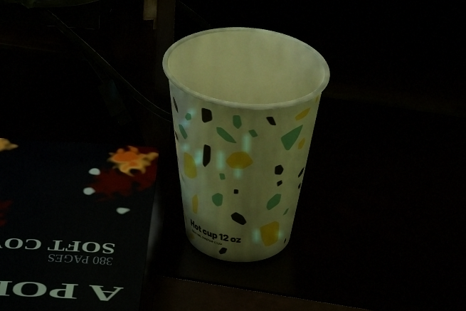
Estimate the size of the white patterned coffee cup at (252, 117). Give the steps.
True size ≈ 12.9 cm
Endpoints: (240, 27), (272, 256)
Size in the image = √((272 - 240)² + (256 - 27)²) = 231 px
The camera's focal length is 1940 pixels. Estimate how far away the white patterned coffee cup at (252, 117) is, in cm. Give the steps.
Distance = focal length × true size / size in the image = 1940 × 12.9 / 231 = 108.3 cm
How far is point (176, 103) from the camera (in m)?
1.046
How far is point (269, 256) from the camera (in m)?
1.090
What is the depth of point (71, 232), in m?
1.051
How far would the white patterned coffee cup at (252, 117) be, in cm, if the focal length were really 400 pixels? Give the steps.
Distance = focal length × true size / size in the image = 400 × 12.9 / 231 = 22.3 cm
